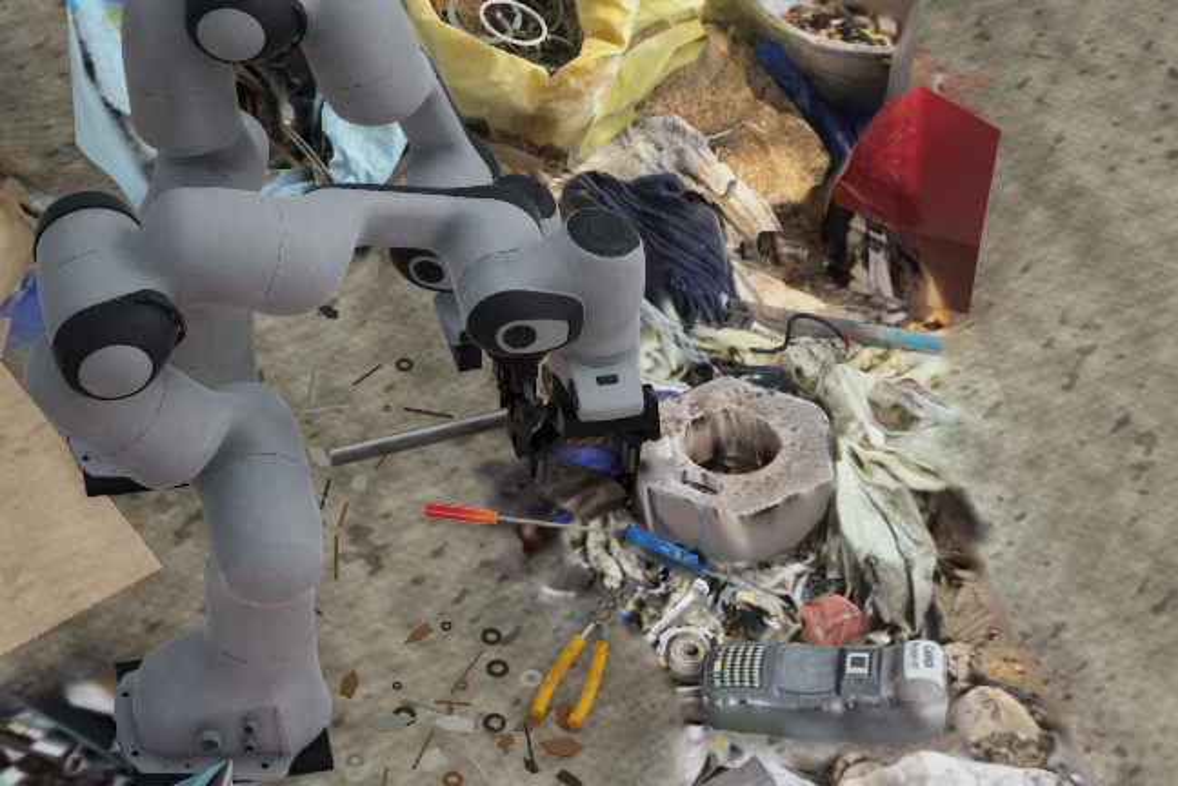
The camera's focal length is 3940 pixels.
1. Can the hand, opened 0.3 feet, get around the red container?
Options: No | Yes
No
2. Figure out the length of the dark grey handheld terminal.
Options: 0.8 feet | 1.4 feet
0.8 feet
3. What is the depth value of the chunky block?
Options: 58.7 feet | 36.4 feet | 14.0 feet | 22.6 feet
14.0 feet
